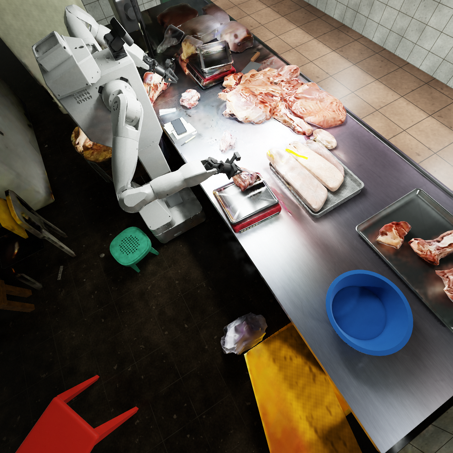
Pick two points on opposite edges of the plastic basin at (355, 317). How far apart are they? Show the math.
Actual span ≈ 36.6 cm
Edges: (342, 339), (396, 285)
Apparent span = √((396 - 342)² + (339 - 285)²) = 76 px
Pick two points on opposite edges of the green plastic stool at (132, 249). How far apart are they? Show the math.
Actual span ≈ 31.7 cm
Edges: (118, 262), (147, 236)
Apparent span = √((147 - 118)² + (262 - 236)²) = 39 px
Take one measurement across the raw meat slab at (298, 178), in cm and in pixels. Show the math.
Actual span ≈ 46.5 cm
Edges: (269, 149), (323, 203)
Apparent span = √((323 - 269)² + (203 - 149)²) = 76 px
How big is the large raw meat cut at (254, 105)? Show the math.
Actual span ≈ 35.4 cm
Edges: (226, 100), (273, 109)
Apparent span = √((273 - 226)² + (109 - 100)²) = 48 px
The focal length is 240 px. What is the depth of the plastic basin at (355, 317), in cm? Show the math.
Distance from the camera = focal length × actual span / apparent span = 240 × 36.6 / 76 = 115.6 cm
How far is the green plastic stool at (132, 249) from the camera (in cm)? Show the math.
Distance from the camera = focal length × actual span / apparent span = 240 × 31.7 / 39 = 195.1 cm
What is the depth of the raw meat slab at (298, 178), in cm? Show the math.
Distance from the camera = focal length × actual span / apparent span = 240 × 46.5 / 76 = 146.8 cm
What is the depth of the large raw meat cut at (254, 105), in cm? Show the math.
Distance from the camera = focal length × actual span / apparent span = 240 × 35.4 / 48 = 177.0 cm
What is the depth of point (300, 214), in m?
1.419
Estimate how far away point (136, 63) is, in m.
1.608
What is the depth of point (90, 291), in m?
2.146
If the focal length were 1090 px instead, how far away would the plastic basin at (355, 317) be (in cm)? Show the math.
Distance from the camera = focal length × actual span / apparent span = 1090 × 36.6 / 76 = 524.9 cm
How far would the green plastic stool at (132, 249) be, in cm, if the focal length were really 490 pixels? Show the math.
Distance from the camera = focal length × actual span / apparent span = 490 × 31.7 / 39 = 398.3 cm
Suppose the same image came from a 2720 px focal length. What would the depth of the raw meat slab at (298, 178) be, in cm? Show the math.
Distance from the camera = focal length × actual span / apparent span = 2720 × 46.5 / 76 = 1664.2 cm
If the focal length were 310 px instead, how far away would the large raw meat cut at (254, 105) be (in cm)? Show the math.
Distance from the camera = focal length × actual span / apparent span = 310 × 35.4 / 48 = 228.6 cm
